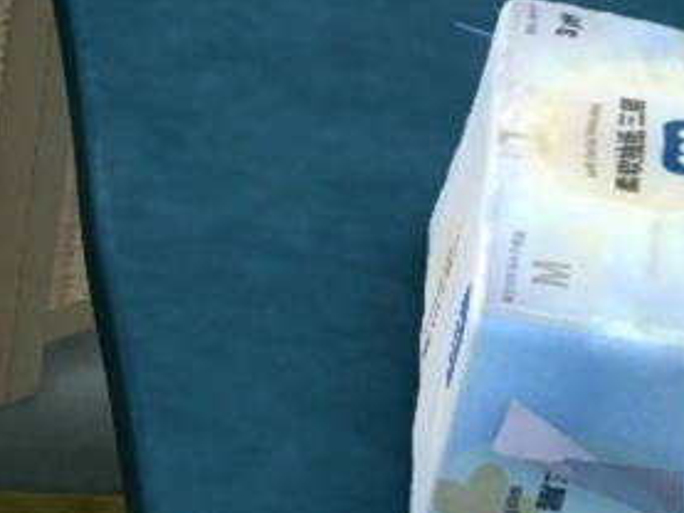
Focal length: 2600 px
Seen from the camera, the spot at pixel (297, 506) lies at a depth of 818 millimetres.
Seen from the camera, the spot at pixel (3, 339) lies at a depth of 1979 millimetres.
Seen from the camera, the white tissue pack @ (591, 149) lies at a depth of 813 millimetres.
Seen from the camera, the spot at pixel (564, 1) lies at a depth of 1124 millimetres.
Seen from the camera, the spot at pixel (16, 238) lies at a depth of 1926 millimetres.
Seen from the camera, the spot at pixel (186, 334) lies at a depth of 882 millimetres.
